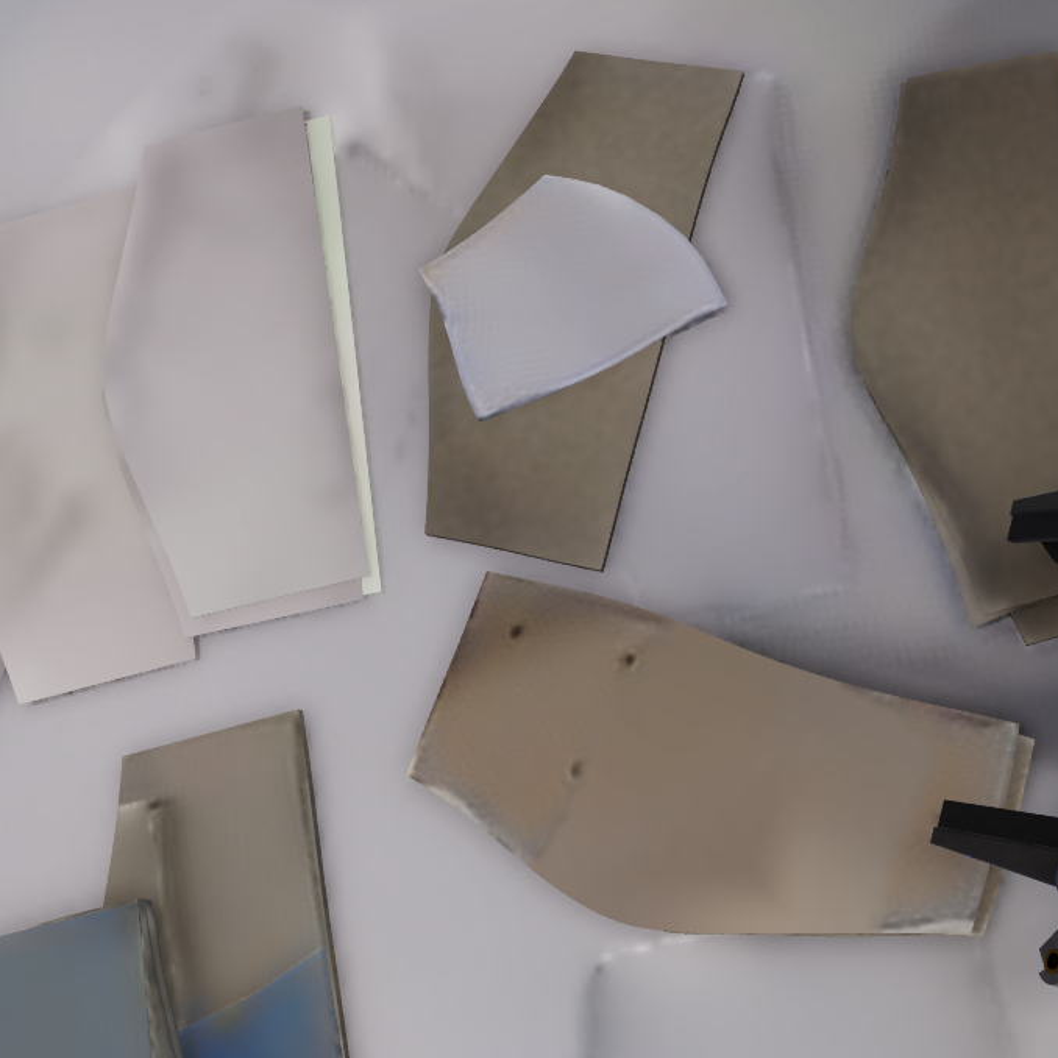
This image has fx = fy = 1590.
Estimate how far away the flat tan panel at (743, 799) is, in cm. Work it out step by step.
True span ≈ 19.1 cm
Edge pixels: (433, 704), (987, 875)
Apparent span = √((987 − 433)² + (875 − 704)²) = 580 px
Depth = focal length × true span ÷ apparent span = 1590 × 19.1 ÷ 580 = 52.4 cm
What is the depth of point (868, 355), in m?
0.552
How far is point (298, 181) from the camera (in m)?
0.619
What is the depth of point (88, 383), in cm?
60.5
